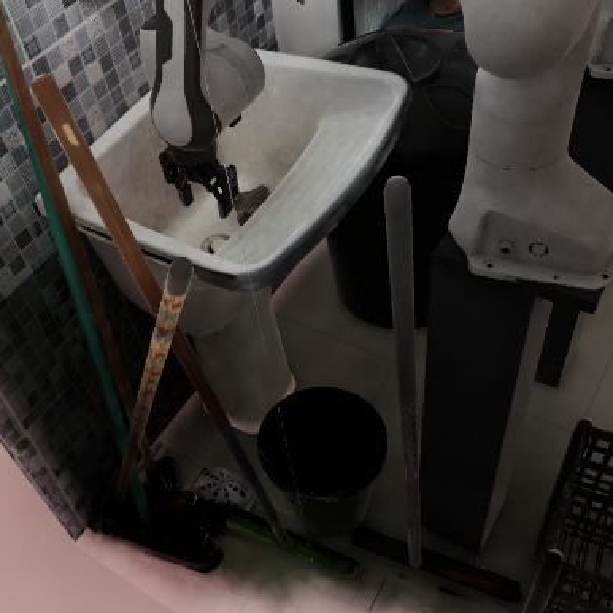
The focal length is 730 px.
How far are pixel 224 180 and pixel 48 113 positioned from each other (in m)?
0.529

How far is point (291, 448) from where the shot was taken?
161.5cm

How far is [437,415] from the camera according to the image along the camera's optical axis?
126.6cm

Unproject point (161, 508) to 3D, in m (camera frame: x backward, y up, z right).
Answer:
(-1.628, -0.462, -0.331)

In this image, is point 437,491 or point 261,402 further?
point 261,402

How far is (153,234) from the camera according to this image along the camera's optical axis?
3.544 feet

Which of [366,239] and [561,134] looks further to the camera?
[366,239]

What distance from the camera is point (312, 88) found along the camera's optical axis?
1354mm

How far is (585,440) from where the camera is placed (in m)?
1.202

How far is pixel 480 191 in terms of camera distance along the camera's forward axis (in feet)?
2.970

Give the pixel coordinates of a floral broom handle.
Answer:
(169, 312)

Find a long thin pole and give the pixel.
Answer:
[402,207]

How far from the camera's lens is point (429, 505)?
59.67 inches

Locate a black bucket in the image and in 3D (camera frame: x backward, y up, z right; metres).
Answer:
[332, 496], at (-1.381, -0.359, 0.048)

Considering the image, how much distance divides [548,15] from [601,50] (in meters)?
0.618

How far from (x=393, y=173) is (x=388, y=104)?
260 mm

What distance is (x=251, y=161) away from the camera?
154.2 cm

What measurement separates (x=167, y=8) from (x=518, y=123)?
41.6cm

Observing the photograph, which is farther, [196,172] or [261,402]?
[261,402]

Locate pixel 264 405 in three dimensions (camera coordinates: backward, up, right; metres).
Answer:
(-1.760, -0.242, -0.103)

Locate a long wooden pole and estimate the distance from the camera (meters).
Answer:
(267, 531), 1.567 meters
